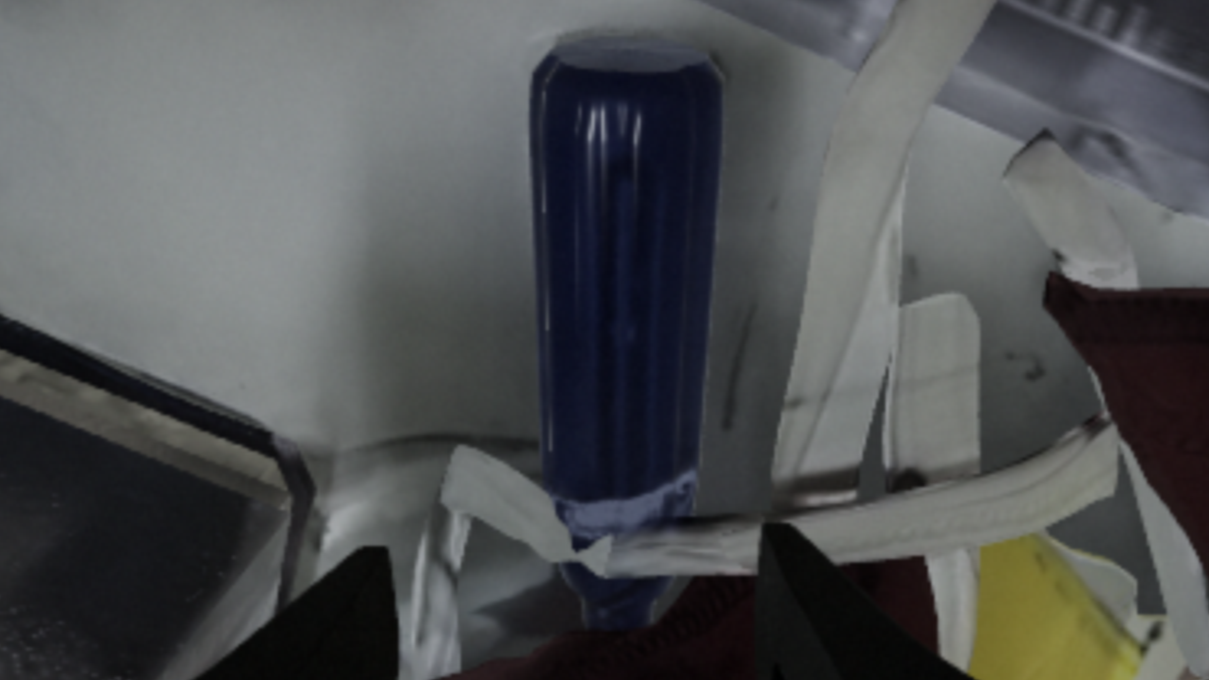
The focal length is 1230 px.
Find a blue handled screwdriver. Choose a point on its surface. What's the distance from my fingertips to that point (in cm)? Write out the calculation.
Where the fingertips would meet: at (574, 580), depth ≈ 12.8 cm
Blue handled screwdriver: at (609, 191), depth ≈ 14.0 cm
Ahead = object depth − fingertip depth = 14.0 − 12.8 = 1.2 cm
Right of the fingertips ≈ 0.4 cm
Down from the fingertips ≈ -4.3 cm
Distance = √(ahead² + right² + down²) = √(1.2² + 0.4² + (-4.3)²) = 4.5 cm
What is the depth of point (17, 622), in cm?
13.5
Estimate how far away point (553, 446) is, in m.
0.160
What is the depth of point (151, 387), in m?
0.188
